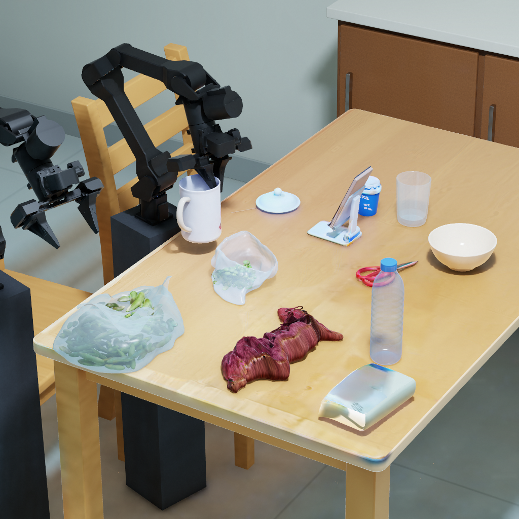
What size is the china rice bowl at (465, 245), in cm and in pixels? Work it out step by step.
Actual size ≈ 13.4 cm
Opposite edges: (430, 247), (495, 247)
Size in the image = 495 − 430 = 65 px
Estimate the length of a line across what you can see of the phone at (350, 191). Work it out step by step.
Actual size ≈ 12.8 cm
Opposite edges: (335, 213), (370, 166)
Size in the image = √((370 − 335)² + (213 − 166)²) = 59 px
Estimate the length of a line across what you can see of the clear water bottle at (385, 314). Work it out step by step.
Actual size ≈ 6.2 cm
Opposite edges: (371, 314), (403, 316)
Size in the image = √((403 − 371)² + (316 − 314)²) = 32 px
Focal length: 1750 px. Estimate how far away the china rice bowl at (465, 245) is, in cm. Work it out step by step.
Distance = focal length × actual size ÷ size in the image = 1750 × 13.4 ÷ 65 = 360.8 cm
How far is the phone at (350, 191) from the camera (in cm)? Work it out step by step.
Distance = focal length × actual size ÷ size in the image = 1750 × 12.8 ÷ 59 = 379.7 cm
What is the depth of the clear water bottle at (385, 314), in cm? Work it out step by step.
Distance = focal length × actual size ÷ size in the image = 1750 × 6.2 ÷ 32 = 339.1 cm
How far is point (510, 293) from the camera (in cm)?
361.9
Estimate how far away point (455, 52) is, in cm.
461.3
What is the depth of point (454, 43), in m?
4.582
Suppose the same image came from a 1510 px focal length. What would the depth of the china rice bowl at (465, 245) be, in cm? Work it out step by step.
Distance = focal length × actual size ÷ size in the image = 1510 × 13.4 ÷ 65 = 311.3 cm
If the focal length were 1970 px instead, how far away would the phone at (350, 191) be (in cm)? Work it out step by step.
Distance = focal length × actual size ÷ size in the image = 1970 × 12.8 ÷ 59 = 427.4 cm
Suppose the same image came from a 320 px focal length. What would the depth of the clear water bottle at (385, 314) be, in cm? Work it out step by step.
Distance = focal length × actual size ÷ size in the image = 320 × 6.2 ÷ 32 = 62.0 cm
